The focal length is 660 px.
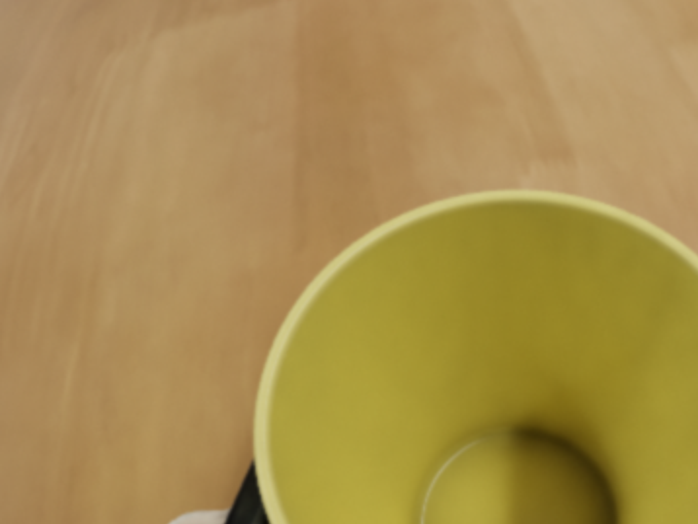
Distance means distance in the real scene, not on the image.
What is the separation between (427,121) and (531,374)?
122 mm

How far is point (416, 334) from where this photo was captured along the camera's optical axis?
0.129 metres

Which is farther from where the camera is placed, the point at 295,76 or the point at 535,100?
the point at 295,76

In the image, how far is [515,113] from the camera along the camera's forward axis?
0.233 meters

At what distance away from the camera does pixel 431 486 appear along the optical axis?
161 mm

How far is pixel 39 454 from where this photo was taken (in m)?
0.196

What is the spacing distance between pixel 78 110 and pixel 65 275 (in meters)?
0.095

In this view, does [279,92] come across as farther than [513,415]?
Yes

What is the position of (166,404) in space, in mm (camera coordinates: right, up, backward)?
(-57, -41, -196)

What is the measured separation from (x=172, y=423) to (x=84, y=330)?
5.3 centimetres

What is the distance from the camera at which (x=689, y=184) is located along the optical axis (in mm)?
203

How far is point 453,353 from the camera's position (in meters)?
0.138

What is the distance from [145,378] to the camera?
202mm

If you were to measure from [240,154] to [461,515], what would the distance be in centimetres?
15.5

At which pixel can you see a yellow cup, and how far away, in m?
[541,396], 0.151 m

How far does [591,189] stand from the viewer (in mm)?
208

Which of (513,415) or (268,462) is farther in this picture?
(513,415)

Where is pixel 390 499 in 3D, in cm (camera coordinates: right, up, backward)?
(0.8, -5.3, -14.3)
